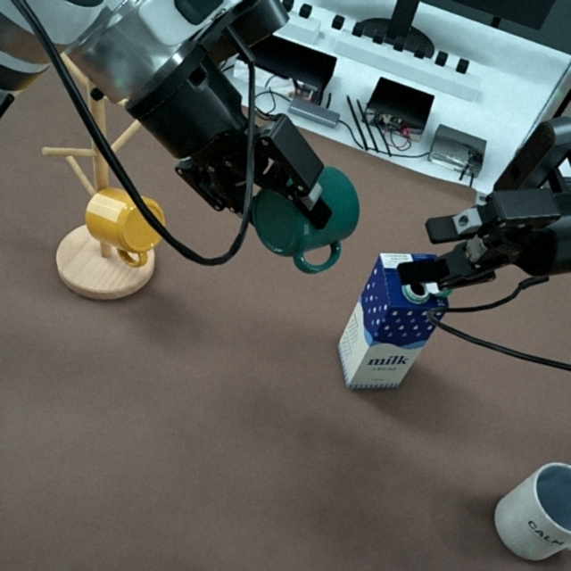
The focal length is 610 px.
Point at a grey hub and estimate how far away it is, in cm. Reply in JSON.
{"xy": [318, 114], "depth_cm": 119.9}
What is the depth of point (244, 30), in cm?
47.7
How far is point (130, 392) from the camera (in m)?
0.765
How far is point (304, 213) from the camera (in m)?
0.509
